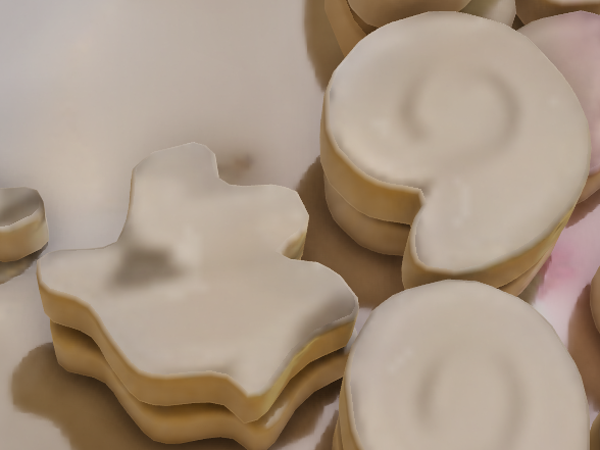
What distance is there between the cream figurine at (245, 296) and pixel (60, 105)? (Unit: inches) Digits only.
3.7
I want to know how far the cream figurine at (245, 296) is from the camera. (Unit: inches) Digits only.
14.3
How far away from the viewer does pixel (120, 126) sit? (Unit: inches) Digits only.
16.8
